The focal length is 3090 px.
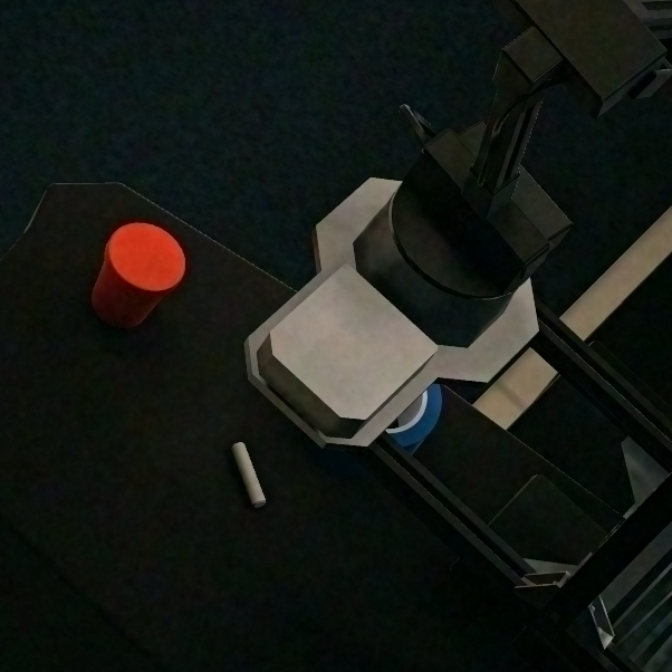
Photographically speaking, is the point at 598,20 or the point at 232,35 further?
the point at 232,35

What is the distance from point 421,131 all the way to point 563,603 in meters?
0.313

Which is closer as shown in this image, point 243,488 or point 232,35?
point 243,488

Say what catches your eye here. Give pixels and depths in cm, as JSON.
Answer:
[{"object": "off-white cylinder", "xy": [240, 451], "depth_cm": 219.0}, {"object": "small red tub", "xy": [146, 261], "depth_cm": 217.6}]

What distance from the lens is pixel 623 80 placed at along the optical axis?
5.651 feet

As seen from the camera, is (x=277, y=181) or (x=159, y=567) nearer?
(x=159, y=567)

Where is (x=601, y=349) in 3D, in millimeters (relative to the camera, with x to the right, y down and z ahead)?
(247, 13, 2885)

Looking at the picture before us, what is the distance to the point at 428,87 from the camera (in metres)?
3.217

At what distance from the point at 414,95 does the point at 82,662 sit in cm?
119.1

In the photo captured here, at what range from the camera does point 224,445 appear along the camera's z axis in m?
2.200

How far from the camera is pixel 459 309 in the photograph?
198.9cm

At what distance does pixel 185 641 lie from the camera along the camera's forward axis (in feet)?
6.903

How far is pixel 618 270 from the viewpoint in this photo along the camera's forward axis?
3.190 m

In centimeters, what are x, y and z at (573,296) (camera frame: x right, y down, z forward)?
(24.1, -4.0, 314.1)

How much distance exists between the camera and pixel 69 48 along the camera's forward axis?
3066mm

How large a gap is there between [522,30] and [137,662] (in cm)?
58.1

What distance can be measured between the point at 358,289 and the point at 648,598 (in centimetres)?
27.6

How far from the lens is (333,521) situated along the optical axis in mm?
2201
